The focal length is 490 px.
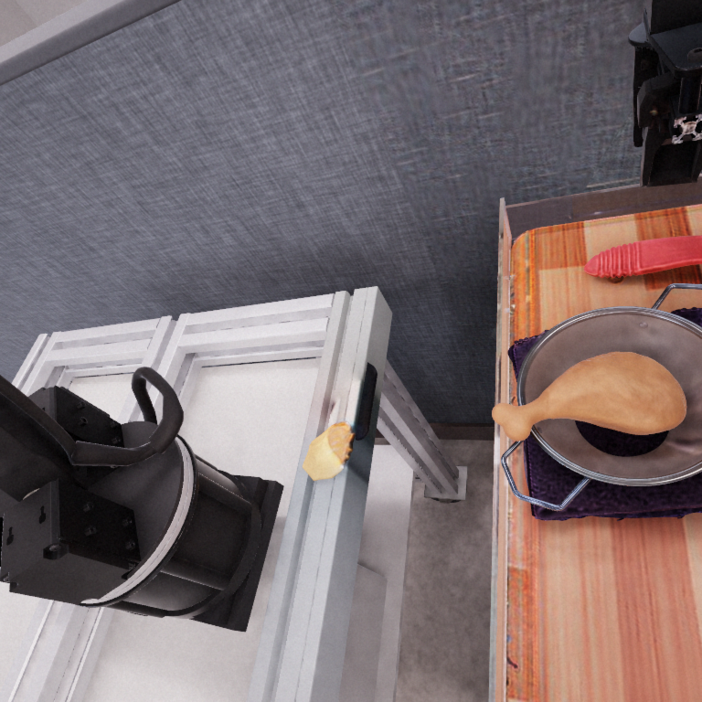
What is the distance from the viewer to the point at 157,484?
248mm

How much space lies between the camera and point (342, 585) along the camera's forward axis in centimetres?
30.6

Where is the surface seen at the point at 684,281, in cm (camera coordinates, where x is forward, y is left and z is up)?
(29.1, -20.0, 4.2)

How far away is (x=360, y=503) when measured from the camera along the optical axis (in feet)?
1.12

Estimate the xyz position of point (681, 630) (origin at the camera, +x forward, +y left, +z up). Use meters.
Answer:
(0.209, -0.142, -0.120)

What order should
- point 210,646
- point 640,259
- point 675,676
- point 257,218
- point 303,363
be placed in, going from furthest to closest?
point 257,218 → point 303,363 → point 210,646 → point 640,259 → point 675,676

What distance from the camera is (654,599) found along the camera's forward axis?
218 millimetres

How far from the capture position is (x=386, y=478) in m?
0.69

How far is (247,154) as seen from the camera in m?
0.42

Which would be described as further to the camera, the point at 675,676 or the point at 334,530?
the point at 334,530

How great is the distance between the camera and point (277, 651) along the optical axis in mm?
285

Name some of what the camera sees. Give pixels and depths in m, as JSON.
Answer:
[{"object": "chicken", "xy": [610, 398], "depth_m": 0.225}, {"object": "spoon", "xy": [632, 262], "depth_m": 0.295}]

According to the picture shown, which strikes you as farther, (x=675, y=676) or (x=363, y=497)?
(x=363, y=497)

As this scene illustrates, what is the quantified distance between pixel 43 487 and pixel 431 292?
0.42 meters

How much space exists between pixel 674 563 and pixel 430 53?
1.075 feet

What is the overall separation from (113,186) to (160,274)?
0.460ft

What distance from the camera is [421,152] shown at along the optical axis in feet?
1.28

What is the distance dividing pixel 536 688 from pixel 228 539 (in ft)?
0.56
